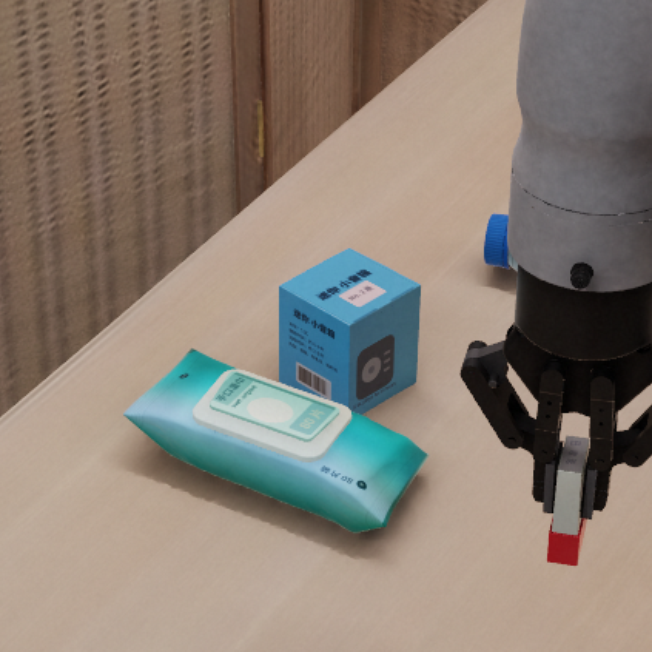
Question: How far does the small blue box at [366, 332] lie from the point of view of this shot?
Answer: roughly 148 centimeters

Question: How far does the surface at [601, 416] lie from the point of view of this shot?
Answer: roughly 117 centimeters

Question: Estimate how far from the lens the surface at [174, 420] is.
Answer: roughly 143 centimeters

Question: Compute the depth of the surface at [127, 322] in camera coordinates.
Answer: roughly 160 centimeters

